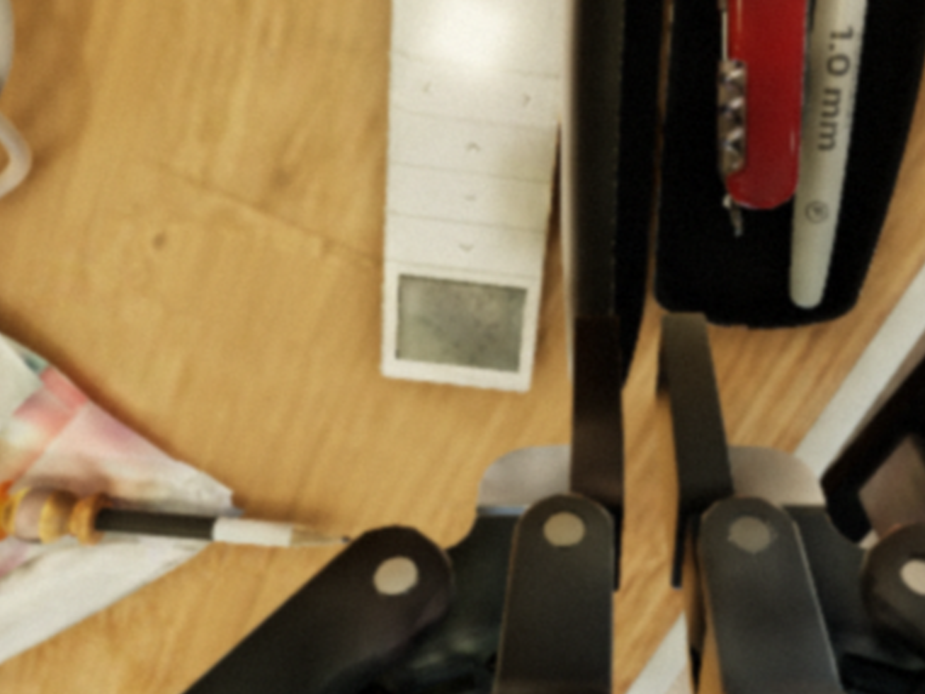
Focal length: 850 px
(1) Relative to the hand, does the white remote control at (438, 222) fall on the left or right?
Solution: left
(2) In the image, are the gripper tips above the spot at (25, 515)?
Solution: yes
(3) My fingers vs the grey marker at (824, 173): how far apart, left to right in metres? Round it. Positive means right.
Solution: +0.05
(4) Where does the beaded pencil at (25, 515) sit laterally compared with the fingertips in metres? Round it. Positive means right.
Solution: -0.18
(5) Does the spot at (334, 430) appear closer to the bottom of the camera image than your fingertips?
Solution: yes
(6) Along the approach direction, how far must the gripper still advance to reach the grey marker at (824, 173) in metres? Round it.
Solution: 0.09
